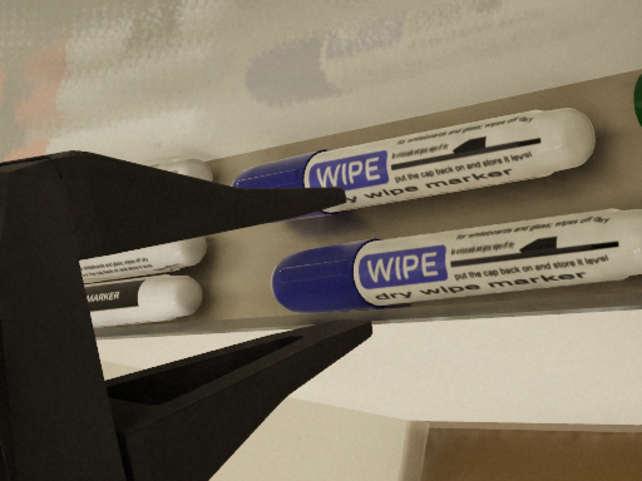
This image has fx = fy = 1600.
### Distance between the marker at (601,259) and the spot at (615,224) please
0.9 centimeters

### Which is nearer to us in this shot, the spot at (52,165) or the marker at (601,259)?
The spot at (52,165)

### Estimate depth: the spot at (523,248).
37.9 centimeters

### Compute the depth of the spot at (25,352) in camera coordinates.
29.5 centimeters

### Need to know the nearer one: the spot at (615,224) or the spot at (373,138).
The spot at (615,224)

